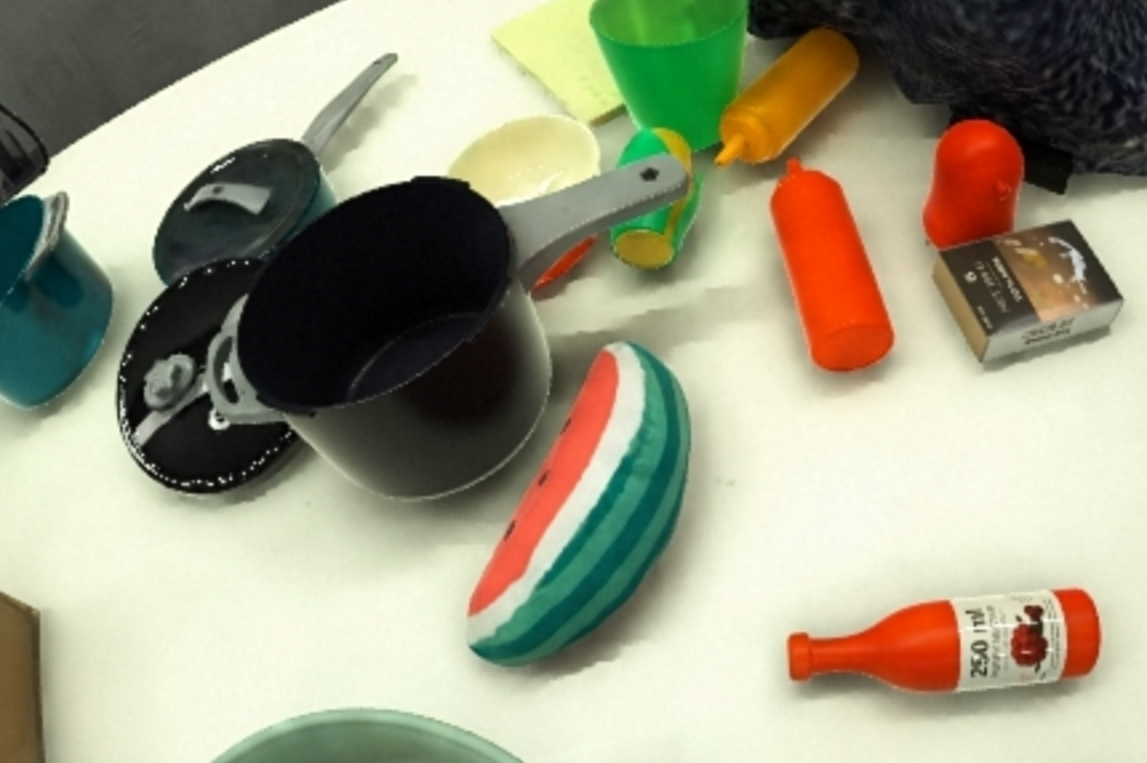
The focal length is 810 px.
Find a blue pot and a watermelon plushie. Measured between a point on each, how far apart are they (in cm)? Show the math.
Blue pot: pixel (22, 337), depth: about 36.0 cm
Watermelon plushie: pixel (545, 558), depth: about 26.8 cm
Gap across the image: about 33.3 cm
Depth gap = 36.0 - 26.8 = 9.2 cm
Total distance = sqrt(gap across the image^2 + depth gap^2) = sqrt(33.3^2 + 9.2^2) = 34.5 cm
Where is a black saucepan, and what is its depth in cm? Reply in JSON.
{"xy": [372, 321], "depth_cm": 36.6}
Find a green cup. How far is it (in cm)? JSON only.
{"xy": [692, 30], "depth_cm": 38.8}
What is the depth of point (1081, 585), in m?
0.278
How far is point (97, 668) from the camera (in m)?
0.326
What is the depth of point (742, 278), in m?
0.362
